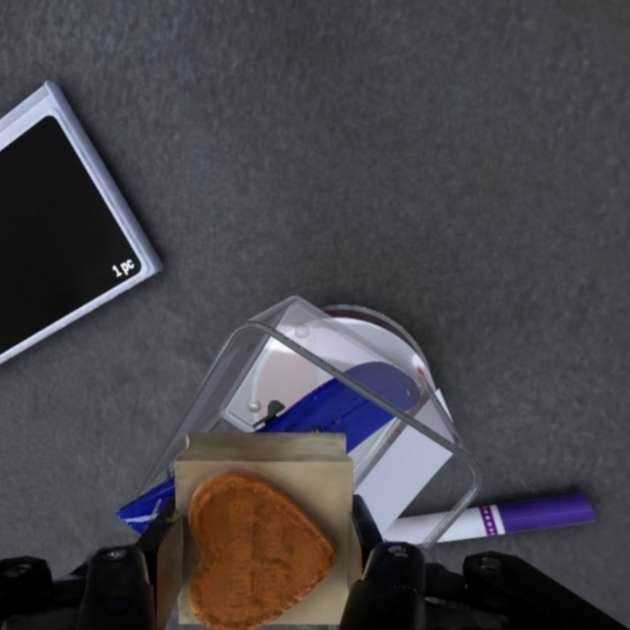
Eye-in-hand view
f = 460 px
Depth check: which is nearer the camera, pixel (310, 603) or pixel (429, 125)? Answer in JSON.
Answer:
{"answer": "pixel (310, 603)"}
Can you measure pixel (562, 25) to pixel (306, 18)? Give it in cm. Answer in JSON.
Answer:
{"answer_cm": 12.0}
Along the viewing direction, how far away is pixel (576, 400)? Give it in cm. Answer in JSON.
Answer:
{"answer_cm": 25.9}
What's the camera depth reading for pixel (306, 18)? Give it in cm. Answer in JSON.
Answer:
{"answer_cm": 21.9}
Depth reading at pixel (78, 125)? Give it in cm. Answer in JSON.
Answer:
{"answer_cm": 24.2}
Tell me the distance between the camera and pixel (562, 25). Give it in cm. Answer in JSON.
Answer:
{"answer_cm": 20.7}
Tell me the distance between the camera and pixel (358, 578). Give it in cm. Answer in JSON.
Answer:
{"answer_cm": 12.3}
